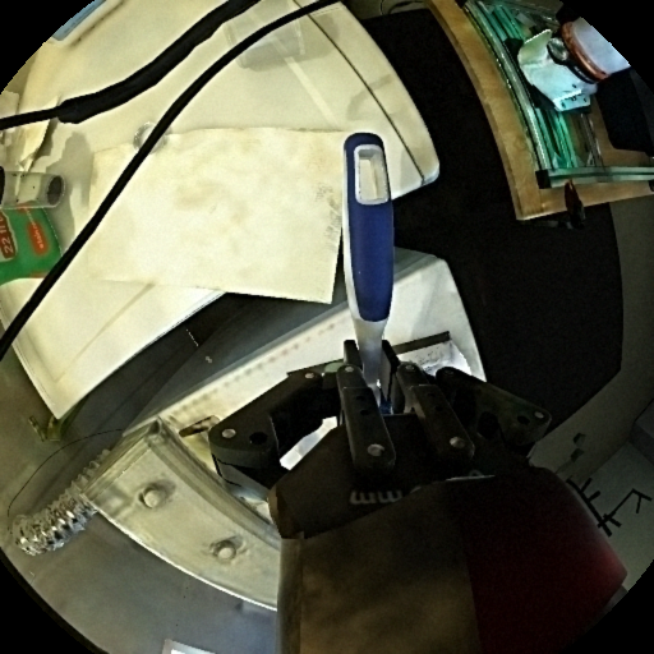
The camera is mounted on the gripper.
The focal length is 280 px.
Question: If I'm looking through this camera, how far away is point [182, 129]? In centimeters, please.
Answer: 19.0

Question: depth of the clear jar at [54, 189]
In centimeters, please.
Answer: 17.5

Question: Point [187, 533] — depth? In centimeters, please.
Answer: 35.2

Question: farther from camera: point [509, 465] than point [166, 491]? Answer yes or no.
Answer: no

